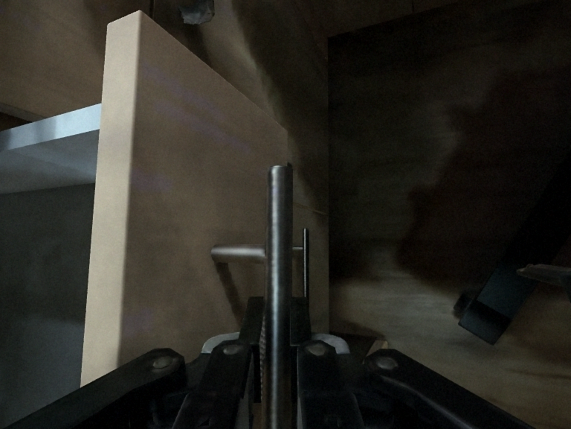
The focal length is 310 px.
Prompt: Which is farther from the spot the photo was taken from, point (70, 124) or point (42, 315)?
Response: point (42, 315)

Prompt: Which sits closer to the camera, point (436, 255) or point (205, 132), in this frame?
Response: point (205, 132)

Prompt: Could you estimate how far point (107, 327) is from the camera (inches)? Number only.
Response: 4.0

Prompt: Depth of point (71, 388) from the viewer (inches)? Number only.
Response: 9.6

Prompt: How far from point (70, 124) is point (107, 327) (inches)? Number only.
Response: 4.1

Prompt: Give me the range from the camera to point (195, 372). Measure in inches. Number only.
Response: 3.5

Prompt: Q: distance between point (42, 315) and point (71, 388) (inches)? Number only.
Response: 2.7

